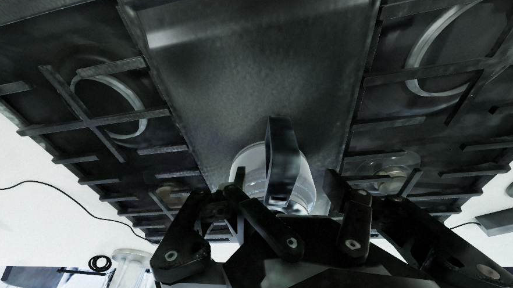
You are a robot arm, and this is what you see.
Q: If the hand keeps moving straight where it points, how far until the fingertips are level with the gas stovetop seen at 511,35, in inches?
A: 2.0 inches
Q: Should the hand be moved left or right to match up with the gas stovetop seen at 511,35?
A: right
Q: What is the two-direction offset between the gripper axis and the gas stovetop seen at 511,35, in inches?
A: 8.2 inches right; 4.8 inches up
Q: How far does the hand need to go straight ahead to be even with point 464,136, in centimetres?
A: 14.5 centimetres
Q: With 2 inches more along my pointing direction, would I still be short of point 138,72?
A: yes
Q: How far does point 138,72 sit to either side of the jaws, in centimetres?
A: 19.6 centimetres left
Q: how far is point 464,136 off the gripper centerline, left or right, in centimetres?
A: 32.2 centimetres right
